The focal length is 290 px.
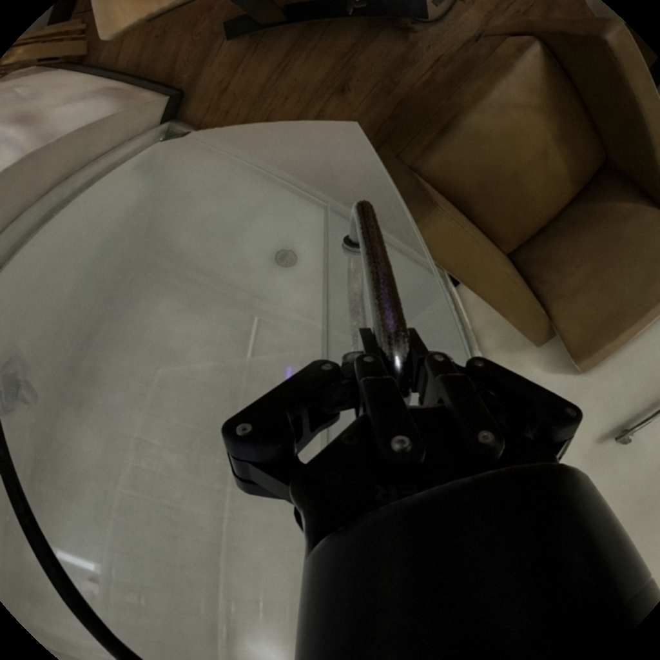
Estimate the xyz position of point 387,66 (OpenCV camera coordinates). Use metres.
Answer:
(0.213, -0.971, 0.764)

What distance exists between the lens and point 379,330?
147mm

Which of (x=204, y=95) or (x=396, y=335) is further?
(x=204, y=95)

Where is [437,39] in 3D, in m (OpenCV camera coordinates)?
(0.395, -1.070, 0.652)

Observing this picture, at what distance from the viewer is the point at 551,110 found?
46.4 centimetres

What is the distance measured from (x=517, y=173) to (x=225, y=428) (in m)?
0.906

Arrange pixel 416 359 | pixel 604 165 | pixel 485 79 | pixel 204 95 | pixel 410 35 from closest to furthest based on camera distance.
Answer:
pixel 416 359 < pixel 485 79 < pixel 604 165 < pixel 410 35 < pixel 204 95

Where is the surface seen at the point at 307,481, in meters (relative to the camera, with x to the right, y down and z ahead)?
(-0.006, 0.039, 0.068)

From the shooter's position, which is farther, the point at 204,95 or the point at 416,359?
the point at 204,95

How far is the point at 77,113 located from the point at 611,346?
63.66 inches

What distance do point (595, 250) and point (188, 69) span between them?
1546 millimetres

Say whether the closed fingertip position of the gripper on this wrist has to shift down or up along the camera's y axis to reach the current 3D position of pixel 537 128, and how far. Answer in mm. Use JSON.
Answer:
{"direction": "up", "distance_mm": 543}

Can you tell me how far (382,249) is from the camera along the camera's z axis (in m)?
0.189

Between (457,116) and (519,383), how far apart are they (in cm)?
75.5

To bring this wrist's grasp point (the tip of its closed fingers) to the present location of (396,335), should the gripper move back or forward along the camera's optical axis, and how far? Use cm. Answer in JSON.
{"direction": "back", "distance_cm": 3.0}

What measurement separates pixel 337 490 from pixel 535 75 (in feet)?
3.014

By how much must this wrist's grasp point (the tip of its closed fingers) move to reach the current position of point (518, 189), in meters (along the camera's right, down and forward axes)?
(0.511, -0.414, 0.489)

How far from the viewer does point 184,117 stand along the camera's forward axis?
0.877 meters

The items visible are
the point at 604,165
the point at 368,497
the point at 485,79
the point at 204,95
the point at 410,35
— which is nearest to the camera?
the point at 368,497

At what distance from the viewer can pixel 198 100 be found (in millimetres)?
832

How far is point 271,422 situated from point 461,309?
1382mm

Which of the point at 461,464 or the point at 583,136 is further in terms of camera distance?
the point at 583,136

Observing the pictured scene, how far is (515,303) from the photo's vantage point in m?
0.690

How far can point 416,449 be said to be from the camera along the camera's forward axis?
0.227ft

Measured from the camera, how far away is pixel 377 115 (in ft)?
3.020

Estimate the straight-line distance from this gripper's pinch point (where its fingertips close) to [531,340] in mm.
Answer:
907

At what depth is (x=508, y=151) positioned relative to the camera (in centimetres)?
58.0
